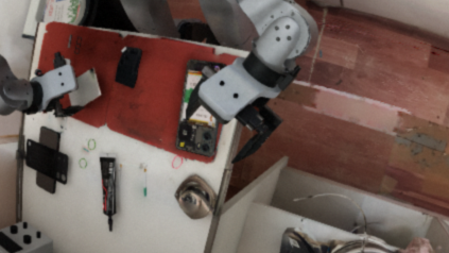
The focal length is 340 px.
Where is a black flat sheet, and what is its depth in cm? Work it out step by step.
Location: (127, 74)
Opposite edges: (124, 84), (132, 46)
Span in pixels = sqrt((132 - 124)^2 + (84 - 46)^2) = 39 px
Actual span ≈ 7.7 cm
Depth = focal length * actual span / span in pixels = 340 * 7.7 / 39 = 67.1 cm
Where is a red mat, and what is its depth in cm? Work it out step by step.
Location: (154, 121)
Opposite edges: (121, 133), (141, 36)
Span in pixels = sqrt((141 - 121)^2 + (133 - 36)^2) = 99 px
Actual span ≈ 19.9 cm
Depth = focal length * actual span / span in pixels = 340 * 19.9 / 99 = 68.3 cm
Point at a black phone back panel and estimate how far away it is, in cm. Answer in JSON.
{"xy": [38, 158], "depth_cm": 78.2}
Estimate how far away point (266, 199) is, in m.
1.130
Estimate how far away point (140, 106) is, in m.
0.653
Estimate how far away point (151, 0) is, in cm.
77.1
